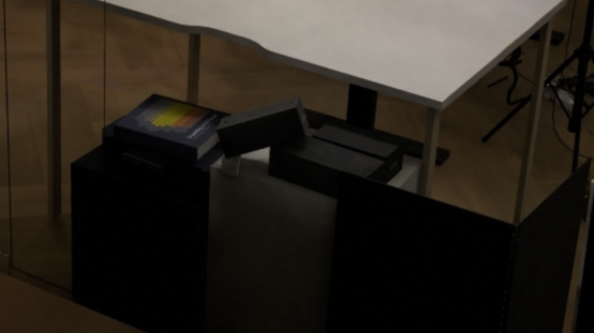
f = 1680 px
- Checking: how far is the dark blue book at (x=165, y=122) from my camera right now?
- 13.8 feet
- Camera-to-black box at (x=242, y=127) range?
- 12.9 feet
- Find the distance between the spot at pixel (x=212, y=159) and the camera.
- 13.6 feet
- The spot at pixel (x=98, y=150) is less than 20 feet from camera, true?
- yes
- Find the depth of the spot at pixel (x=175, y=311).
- 14.0 feet
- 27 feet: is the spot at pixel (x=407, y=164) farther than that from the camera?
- no
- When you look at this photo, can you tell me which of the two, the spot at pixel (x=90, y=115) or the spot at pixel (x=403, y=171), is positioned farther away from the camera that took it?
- the spot at pixel (x=90, y=115)
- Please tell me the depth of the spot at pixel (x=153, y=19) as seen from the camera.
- 14.0 feet
